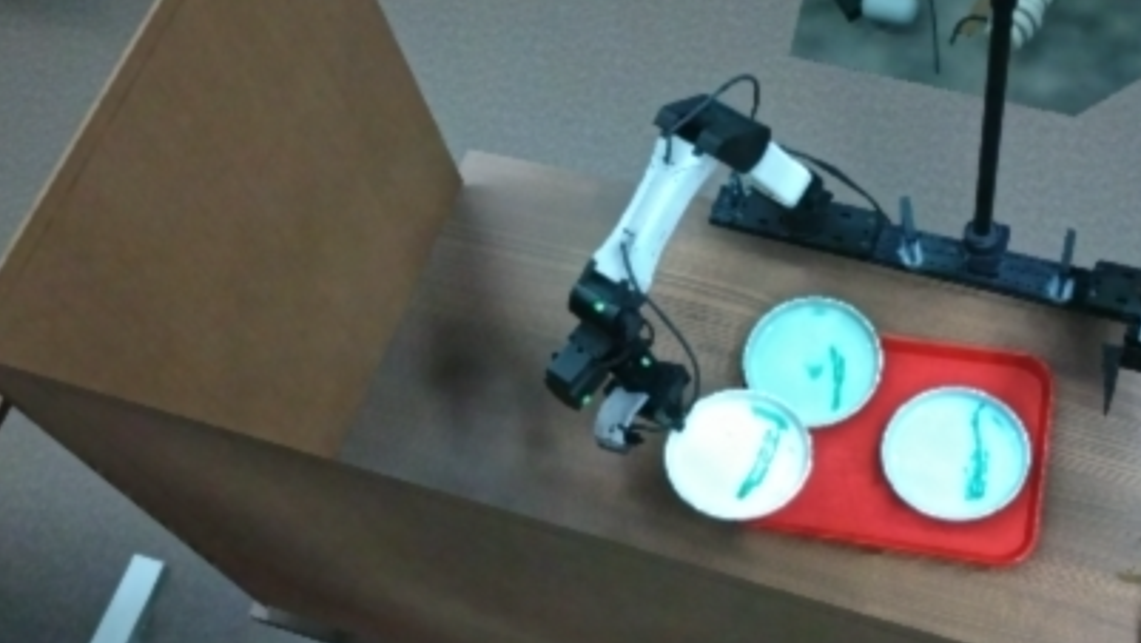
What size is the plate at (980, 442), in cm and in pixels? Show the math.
Real size: about 18.2 cm
Edges: (906, 404), (1005, 503)
Size in pixels = sqrt((1005 - 906)^2 + (503 - 404)^2) = 140 px
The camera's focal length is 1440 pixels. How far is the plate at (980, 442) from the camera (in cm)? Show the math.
Depth = focal length * real size / size in pixels = 1440 * 18.2 / 140 = 187.2 cm
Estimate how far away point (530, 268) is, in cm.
215.4
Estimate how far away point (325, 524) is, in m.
1.420
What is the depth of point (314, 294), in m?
1.907
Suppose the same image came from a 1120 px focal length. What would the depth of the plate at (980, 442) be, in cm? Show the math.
Depth = focal length * real size / size in pixels = 1120 * 18.2 / 140 = 145.6 cm
